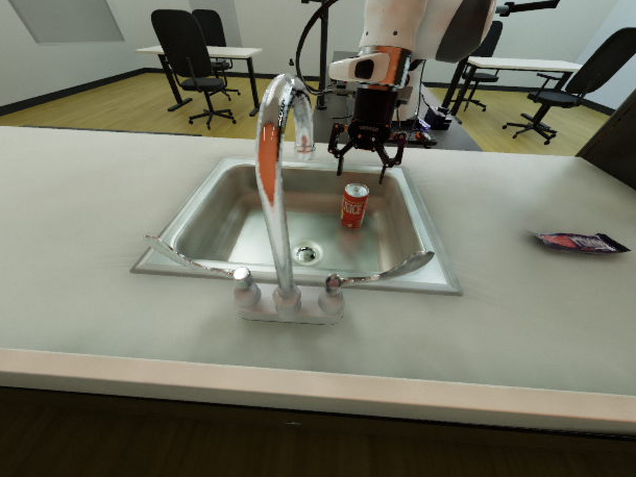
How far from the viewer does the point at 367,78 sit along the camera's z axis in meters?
0.321

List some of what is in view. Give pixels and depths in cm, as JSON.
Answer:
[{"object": "faucet spout", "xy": [270, 158], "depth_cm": 12.2}, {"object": "red can", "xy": [352, 214], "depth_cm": 49.6}, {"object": "faucet handle", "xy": [241, 275], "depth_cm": 23.2}, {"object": "purple snack bar", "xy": [554, 242], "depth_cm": 34.7}]

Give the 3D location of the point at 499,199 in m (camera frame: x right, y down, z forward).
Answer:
(0.394, -0.084, 0.453)

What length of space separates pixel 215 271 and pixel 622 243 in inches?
26.46

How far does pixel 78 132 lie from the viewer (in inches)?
25.04

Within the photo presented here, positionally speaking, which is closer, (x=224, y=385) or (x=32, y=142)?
(x=224, y=385)

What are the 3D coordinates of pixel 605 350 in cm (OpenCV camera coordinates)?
(34.3, 13.4, 25.1)

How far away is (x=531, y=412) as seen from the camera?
5.05 inches

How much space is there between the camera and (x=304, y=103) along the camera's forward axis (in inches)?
6.31

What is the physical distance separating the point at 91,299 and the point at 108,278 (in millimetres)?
32

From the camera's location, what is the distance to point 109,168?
50.4cm

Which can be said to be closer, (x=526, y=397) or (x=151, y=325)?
(x=526, y=397)

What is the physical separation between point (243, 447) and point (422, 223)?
3.394ft

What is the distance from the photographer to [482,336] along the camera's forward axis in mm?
259

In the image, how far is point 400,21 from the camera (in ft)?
0.967

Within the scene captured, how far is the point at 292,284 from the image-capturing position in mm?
223

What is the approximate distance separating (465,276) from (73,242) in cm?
62.4

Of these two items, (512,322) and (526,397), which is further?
(512,322)
